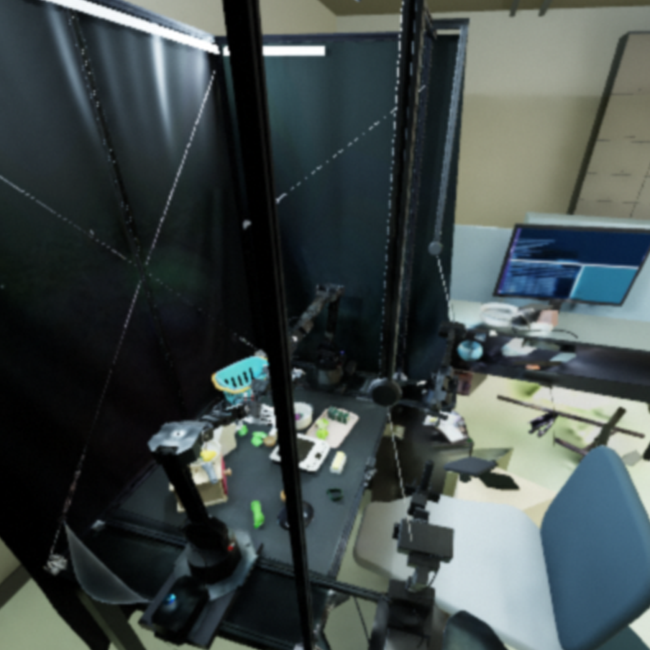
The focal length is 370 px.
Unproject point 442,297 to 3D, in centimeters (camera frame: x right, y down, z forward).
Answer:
(53.5, -10.3, 166.1)

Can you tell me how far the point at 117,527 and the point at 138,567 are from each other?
156mm

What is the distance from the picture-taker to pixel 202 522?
2.874ft

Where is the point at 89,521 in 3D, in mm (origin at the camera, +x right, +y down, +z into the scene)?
(-701, 603, 1130)

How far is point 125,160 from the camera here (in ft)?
3.90

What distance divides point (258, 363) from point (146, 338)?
1.900 feet

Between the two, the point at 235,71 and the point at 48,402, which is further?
the point at 48,402

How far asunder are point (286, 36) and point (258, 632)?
176.7 centimetres

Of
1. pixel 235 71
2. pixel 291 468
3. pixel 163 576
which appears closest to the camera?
pixel 235 71

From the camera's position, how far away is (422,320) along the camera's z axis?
1.69m

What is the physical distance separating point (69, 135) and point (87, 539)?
107.8 cm

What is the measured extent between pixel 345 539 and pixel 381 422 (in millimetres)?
556

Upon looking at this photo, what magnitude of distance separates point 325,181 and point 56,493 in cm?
135.3

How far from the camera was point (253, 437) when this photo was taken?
57.51 inches

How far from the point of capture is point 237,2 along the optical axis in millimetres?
311

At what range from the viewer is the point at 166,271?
1363 millimetres

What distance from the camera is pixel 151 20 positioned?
123.8cm

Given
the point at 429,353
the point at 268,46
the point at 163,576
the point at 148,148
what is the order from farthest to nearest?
the point at 429,353 > the point at 268,46 > the point at 148,148 > the point at 163,576

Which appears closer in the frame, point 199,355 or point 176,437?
point 176,437

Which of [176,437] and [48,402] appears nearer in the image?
[176,437]

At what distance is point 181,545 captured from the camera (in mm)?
1040

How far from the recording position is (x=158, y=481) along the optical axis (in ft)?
4.21

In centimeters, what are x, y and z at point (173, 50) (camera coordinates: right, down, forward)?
(-45.7, -83.1, 135.4)
